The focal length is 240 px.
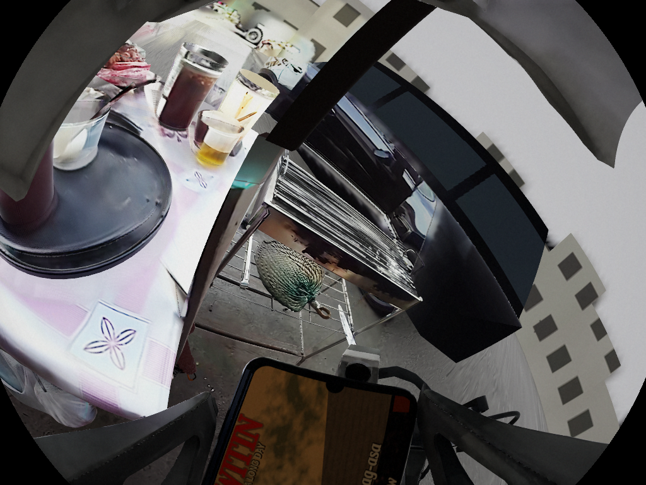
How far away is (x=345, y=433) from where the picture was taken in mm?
69

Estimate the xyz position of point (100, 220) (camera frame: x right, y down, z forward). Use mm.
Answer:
(-243, -24, 184)

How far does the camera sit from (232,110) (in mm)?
387

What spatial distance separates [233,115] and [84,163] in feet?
0.92

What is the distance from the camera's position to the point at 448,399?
63mm

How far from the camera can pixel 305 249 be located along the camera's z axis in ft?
1.67

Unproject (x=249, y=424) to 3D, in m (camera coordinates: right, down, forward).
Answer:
(-0.028, 0.069, 0.070)

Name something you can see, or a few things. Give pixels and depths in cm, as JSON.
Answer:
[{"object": "plastic cup", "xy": [219, 139], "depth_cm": 34.5}, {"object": "green woven fan", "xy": [303, 281], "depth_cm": 80.9}, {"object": "round tray", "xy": [89, 225], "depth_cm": 17.0}, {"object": "brown drink glass", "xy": [183, 86], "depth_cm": 30.9}]

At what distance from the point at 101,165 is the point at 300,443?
36.4 cm

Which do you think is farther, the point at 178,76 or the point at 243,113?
the point at 243,113

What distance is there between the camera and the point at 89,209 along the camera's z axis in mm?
177

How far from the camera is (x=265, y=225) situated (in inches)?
18.40

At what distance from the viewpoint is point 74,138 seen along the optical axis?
154mm

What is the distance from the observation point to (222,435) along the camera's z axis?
66 millimetres

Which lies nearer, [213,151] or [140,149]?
[140,149]

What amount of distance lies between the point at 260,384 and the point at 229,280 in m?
0.92

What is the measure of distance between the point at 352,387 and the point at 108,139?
0.43 m

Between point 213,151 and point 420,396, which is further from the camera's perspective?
point 213,151
